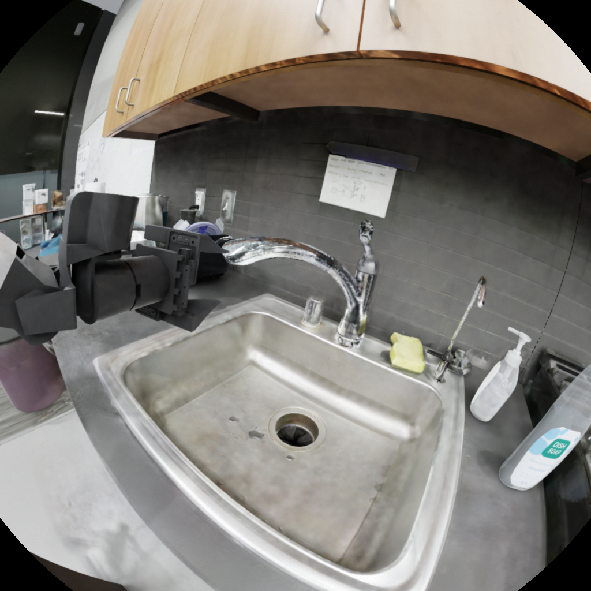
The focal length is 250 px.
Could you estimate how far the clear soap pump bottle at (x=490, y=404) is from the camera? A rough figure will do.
30 cm.
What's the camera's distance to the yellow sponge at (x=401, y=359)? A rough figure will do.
45 cm.
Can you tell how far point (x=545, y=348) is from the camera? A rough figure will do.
37 cm.
